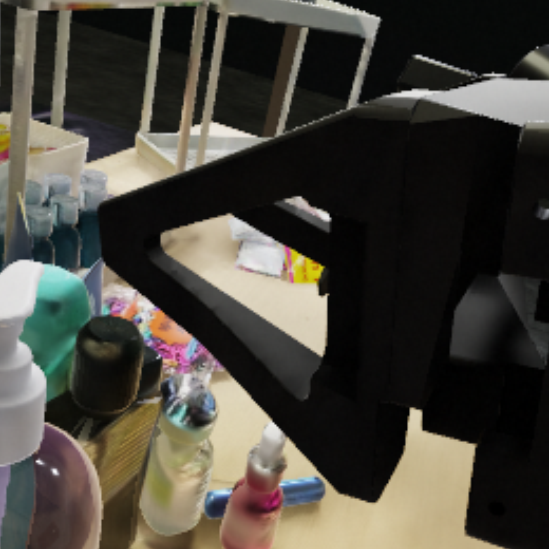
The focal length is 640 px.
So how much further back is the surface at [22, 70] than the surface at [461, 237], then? approx. 330 mm
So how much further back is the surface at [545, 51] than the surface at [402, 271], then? approx. 390 mm
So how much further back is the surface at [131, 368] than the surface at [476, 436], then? approx. 159 mm
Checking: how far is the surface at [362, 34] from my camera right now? approx. 941 mm
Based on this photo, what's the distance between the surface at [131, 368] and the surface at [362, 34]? approx. 795 mm
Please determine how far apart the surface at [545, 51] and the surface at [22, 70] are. approx. 376 mm
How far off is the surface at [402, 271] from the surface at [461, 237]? approx. 10 mm
